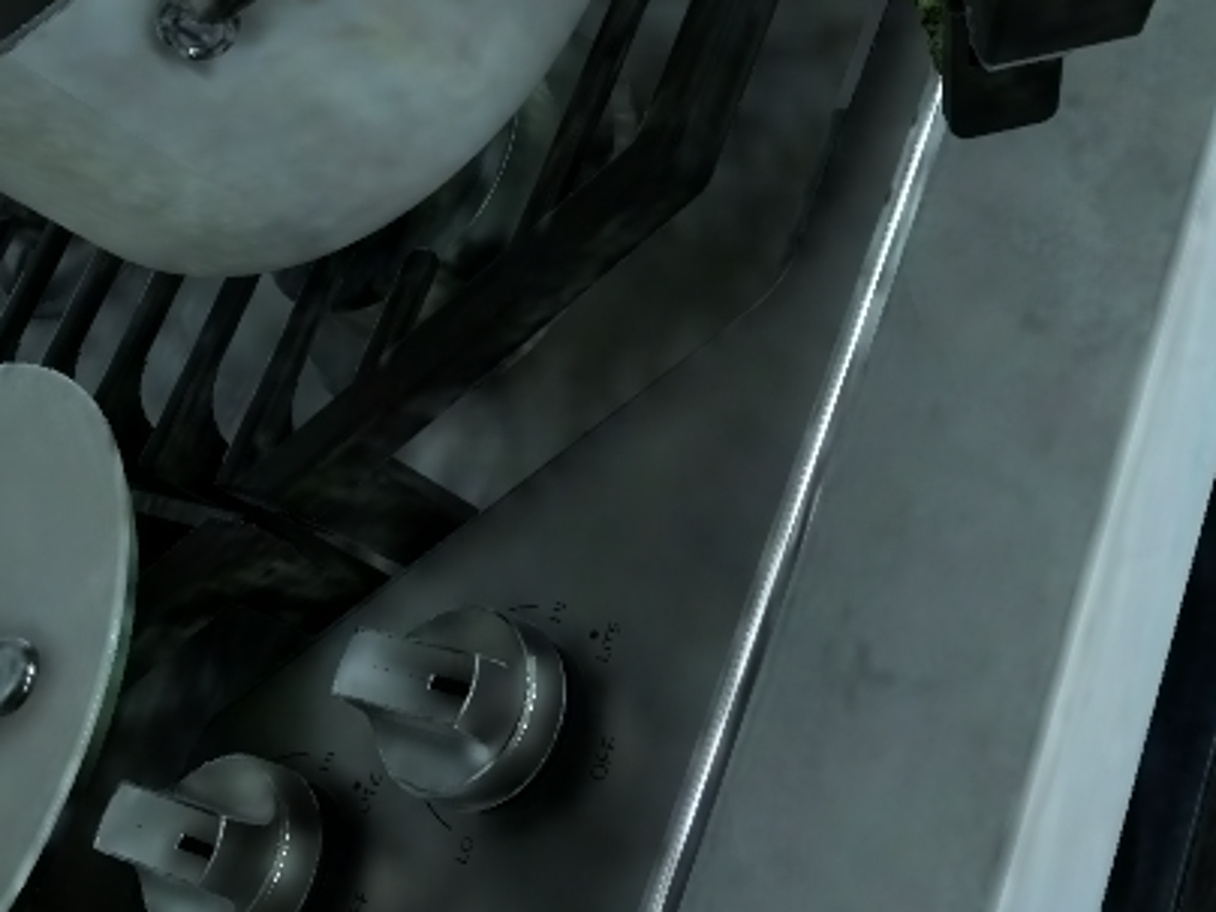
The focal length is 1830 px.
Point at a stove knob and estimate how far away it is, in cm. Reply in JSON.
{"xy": [230, 895], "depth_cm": 38.5}
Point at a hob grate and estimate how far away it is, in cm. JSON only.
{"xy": [486, 323], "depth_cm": 42.1}
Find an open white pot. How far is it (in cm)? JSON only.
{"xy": [296, 1], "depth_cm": 37.7}
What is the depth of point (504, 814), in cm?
39.3
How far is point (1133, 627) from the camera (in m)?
0.363
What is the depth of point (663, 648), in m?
0.393
